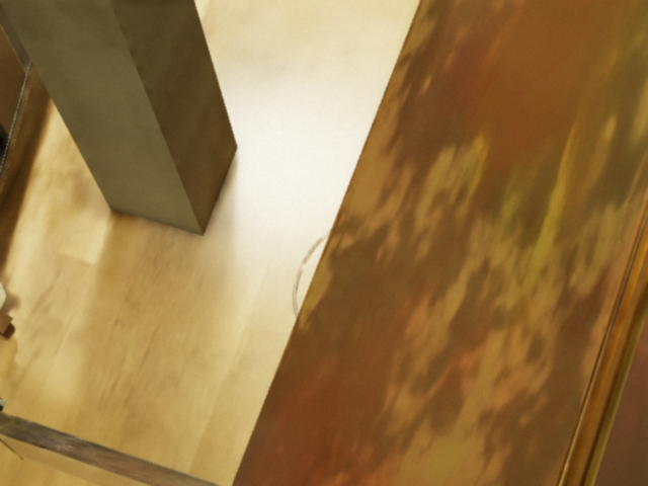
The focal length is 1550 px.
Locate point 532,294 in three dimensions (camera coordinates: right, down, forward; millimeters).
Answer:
(139, 34, 1030)

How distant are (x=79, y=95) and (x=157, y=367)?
0.446 m

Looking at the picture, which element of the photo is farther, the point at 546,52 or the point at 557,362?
the point at 546,52

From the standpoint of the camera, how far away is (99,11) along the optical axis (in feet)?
5.089

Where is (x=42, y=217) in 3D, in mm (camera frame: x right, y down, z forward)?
(-394, -36, 2159)

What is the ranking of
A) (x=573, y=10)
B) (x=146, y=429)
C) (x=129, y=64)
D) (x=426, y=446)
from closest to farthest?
(x=426, y=446), (x=573, y=10), (x=129, y=64), (x=146, y=429)

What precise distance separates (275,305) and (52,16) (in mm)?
624

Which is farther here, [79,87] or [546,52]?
[79,87]

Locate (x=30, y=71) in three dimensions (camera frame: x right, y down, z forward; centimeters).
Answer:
(-40.0, -23.4, 210.9)

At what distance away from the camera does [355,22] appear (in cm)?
223.3

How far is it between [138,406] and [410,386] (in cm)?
103.3

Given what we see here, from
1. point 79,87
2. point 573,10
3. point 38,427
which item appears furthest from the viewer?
point 79,87

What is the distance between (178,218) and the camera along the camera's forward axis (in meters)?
2.093

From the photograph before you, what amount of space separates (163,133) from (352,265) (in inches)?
26.32

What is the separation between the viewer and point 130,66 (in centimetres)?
165.6

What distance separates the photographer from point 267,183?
7.072ft

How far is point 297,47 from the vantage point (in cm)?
222.6

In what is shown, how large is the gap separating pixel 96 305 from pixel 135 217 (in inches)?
5.36

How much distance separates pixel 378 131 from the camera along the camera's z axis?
1.265 meters

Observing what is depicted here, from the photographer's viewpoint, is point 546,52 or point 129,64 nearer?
point 546,52

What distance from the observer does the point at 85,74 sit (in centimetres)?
172.1

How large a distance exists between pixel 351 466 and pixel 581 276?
215mm

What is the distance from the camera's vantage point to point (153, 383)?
6.781 feet
